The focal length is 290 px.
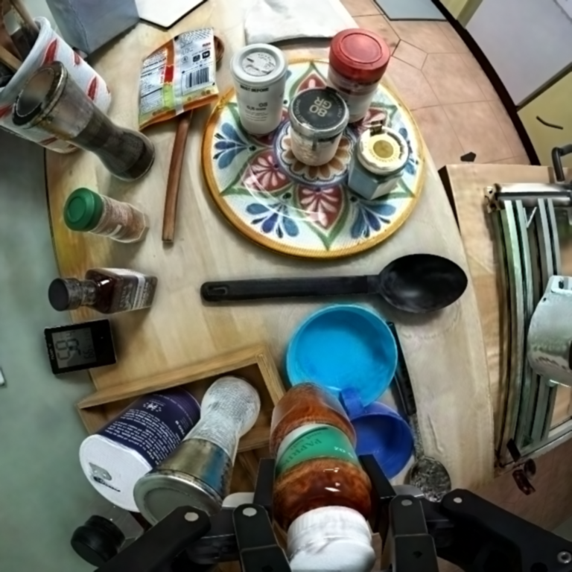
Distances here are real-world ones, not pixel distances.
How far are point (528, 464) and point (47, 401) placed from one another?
766 mm

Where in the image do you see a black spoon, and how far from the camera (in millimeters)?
(417, 284), 320 millimeters

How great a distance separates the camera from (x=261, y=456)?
32.7 centimetres

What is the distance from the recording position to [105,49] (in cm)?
32.3

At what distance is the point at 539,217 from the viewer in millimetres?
335

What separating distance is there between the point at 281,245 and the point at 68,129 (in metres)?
0.245

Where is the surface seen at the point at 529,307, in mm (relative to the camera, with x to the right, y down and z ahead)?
(374, 34, 342)

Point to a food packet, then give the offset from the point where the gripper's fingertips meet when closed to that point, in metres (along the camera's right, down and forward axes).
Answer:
[187, 53], offset (-0.142, -0.390, 0.158)

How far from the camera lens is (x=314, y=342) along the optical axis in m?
0.325

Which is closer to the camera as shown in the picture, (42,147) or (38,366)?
(38,366)

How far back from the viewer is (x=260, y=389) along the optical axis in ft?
1.063

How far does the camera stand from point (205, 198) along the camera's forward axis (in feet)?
1.075

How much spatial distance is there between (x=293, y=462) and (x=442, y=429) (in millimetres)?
330

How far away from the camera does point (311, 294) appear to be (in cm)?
31.4

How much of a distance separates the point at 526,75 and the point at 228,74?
1622mm

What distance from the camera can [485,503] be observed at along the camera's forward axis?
6.5 centimetres

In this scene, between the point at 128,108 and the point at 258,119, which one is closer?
the point at 258,119

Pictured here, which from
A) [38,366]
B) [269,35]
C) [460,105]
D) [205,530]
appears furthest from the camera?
[460,105]

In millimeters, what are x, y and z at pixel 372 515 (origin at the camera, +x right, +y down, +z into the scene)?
(35, 94, 91)
